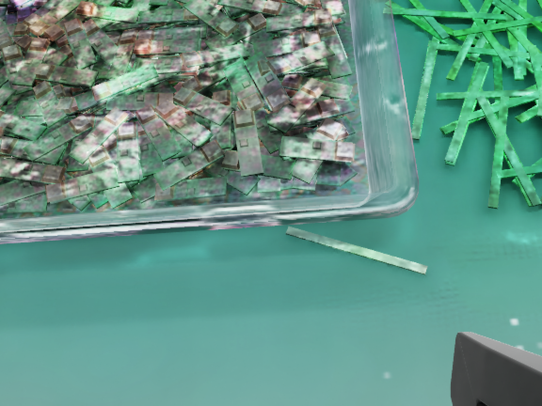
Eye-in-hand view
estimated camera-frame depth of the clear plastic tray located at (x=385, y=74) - 31cm.
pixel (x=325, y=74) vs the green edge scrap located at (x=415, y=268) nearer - The green edge scrap located at (x=415, y=268).
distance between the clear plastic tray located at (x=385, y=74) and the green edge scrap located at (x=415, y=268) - 9cm.
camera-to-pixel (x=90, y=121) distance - 33cm.
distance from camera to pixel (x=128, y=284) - 30cm.
